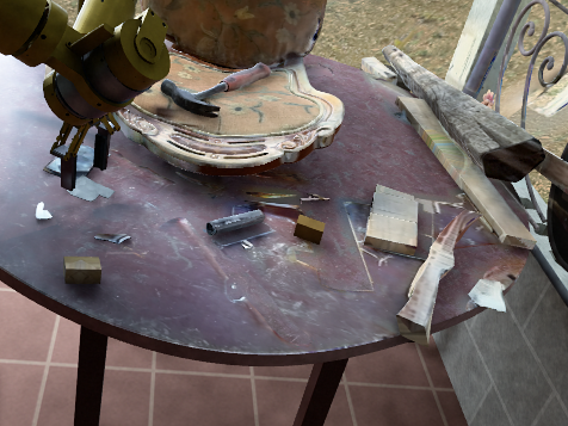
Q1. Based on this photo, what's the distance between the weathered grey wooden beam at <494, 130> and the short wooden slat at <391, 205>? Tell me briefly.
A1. Approximately 0.30 m.

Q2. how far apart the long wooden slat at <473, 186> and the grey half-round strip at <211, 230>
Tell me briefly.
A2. I'd say 0.63 m.

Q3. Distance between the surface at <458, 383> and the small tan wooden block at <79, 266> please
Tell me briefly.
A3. Around 1.46 m, point to point.

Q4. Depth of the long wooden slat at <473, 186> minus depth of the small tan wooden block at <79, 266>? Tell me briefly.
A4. 0.49 m farther.

